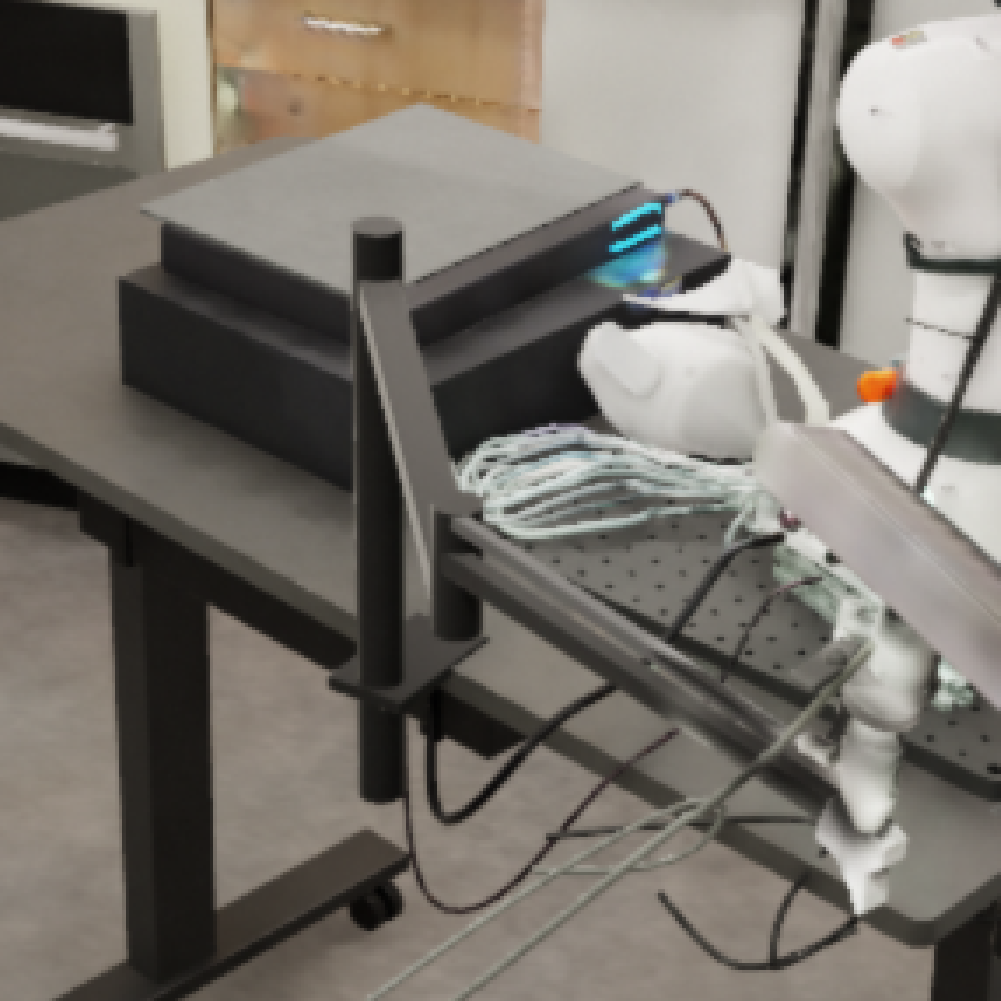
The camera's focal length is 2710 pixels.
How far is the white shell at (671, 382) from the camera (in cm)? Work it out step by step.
Physical span ≈ 15.8 cm
Opposite edges: (602, 408), (783, 341)
Span in pixels = √((783 − 602)² + (408 − 341)²) = 193 px
Distance from the camera = focal length × physical span ÷ span in pixels = 2710 × 15.8 ÷ 193 = 221.9 cm
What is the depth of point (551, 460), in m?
2.004
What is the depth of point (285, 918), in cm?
285.8
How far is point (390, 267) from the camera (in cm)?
163.9
